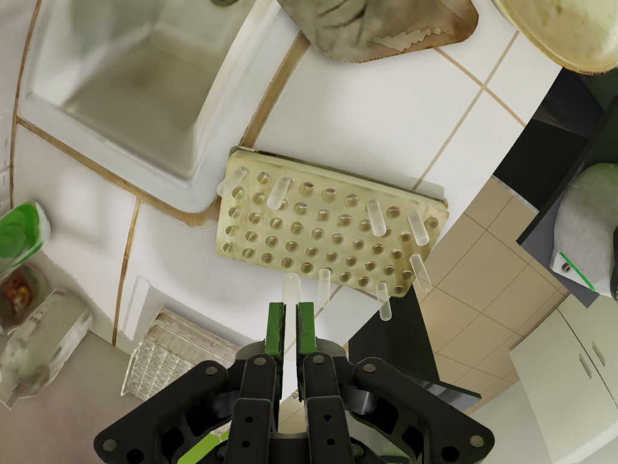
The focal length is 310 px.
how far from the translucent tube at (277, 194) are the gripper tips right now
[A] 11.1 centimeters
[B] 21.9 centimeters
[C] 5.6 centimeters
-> A
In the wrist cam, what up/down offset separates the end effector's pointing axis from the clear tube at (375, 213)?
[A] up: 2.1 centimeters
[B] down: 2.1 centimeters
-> A
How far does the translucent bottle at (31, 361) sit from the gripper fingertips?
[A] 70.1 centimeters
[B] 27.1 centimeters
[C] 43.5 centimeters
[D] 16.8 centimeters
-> C
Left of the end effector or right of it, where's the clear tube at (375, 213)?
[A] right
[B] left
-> A
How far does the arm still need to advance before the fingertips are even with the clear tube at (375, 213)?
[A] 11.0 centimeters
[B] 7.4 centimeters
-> A
